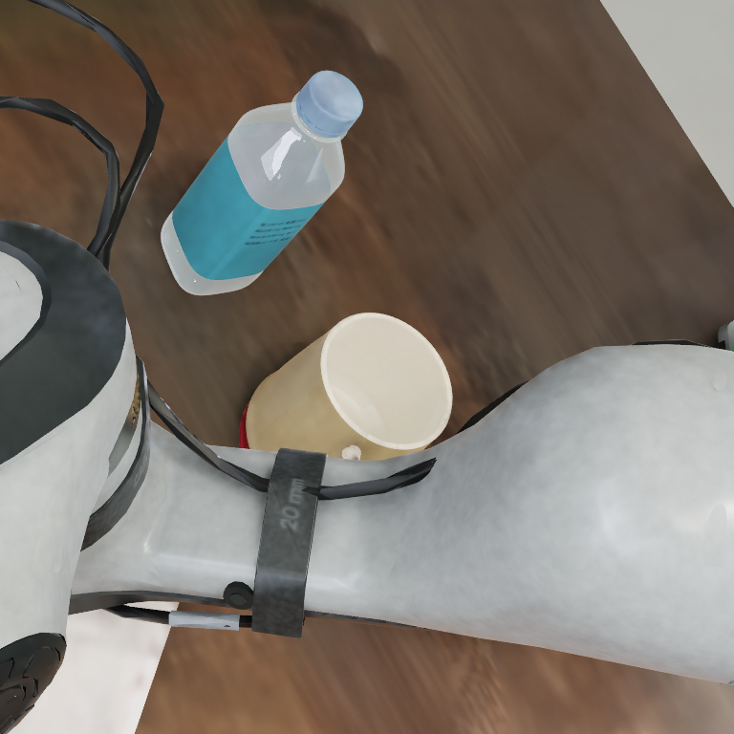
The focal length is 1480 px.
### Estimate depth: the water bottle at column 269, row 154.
75.1 centimetres.

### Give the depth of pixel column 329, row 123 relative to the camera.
Somewhere near 73.1 centimetres.

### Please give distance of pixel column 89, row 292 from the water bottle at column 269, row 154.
Straight line: 28.8 centimetres.

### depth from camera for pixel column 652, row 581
Roughly 45.2 centimetres from the viewpoint.

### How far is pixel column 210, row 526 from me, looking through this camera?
It's 56.6 centimetres away.

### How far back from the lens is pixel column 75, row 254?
Looks like 48.9 centimetres.

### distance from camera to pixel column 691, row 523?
About 44.7 centimetres.

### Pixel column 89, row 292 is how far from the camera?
About 47.8 centimetres from the camera.

